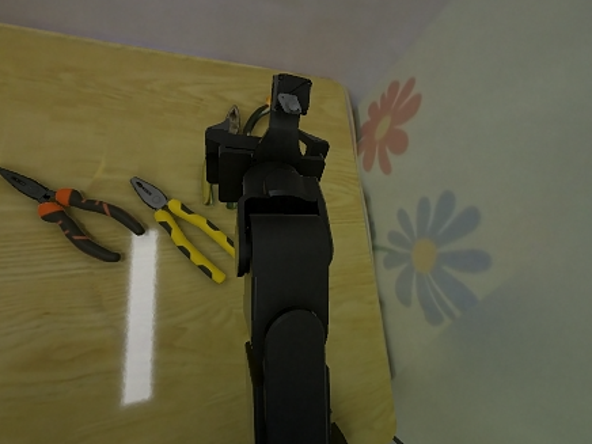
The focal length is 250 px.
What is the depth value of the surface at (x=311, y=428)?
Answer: About 0.178 m.
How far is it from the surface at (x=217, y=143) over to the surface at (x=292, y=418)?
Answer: About 0.220 m.
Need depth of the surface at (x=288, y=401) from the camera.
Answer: About 0.172 m.
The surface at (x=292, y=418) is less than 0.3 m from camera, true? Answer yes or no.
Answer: Yes.
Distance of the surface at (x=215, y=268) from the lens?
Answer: About 0.331 m.
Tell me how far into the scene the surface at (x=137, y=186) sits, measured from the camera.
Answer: About 0.326 m.
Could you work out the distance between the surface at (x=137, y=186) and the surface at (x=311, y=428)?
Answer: About 0.319 m.
